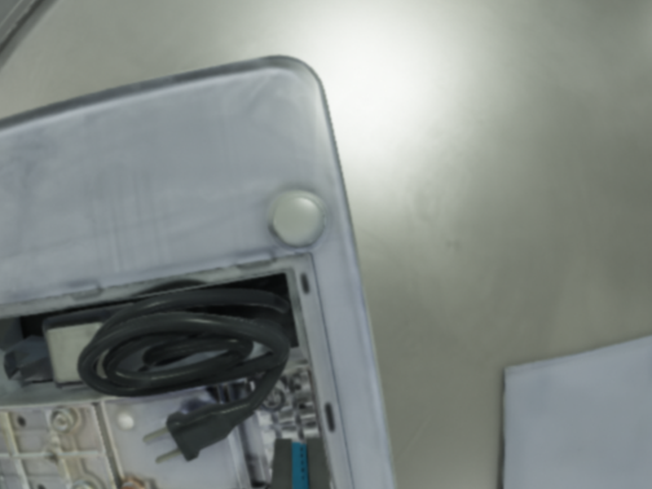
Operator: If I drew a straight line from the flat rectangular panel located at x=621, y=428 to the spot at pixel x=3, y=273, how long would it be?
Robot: 466 millimeters
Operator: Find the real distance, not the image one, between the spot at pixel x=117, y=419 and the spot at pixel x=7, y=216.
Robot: 112 millimeters
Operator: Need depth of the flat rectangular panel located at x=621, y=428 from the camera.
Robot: 337 millimeters
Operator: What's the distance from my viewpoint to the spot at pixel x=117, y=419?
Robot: 202 millimeters
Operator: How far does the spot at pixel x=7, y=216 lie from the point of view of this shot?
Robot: 187 millimeters
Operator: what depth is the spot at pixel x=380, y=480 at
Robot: 200 millimeters
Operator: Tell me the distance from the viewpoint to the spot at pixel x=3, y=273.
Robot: 186 millimeters
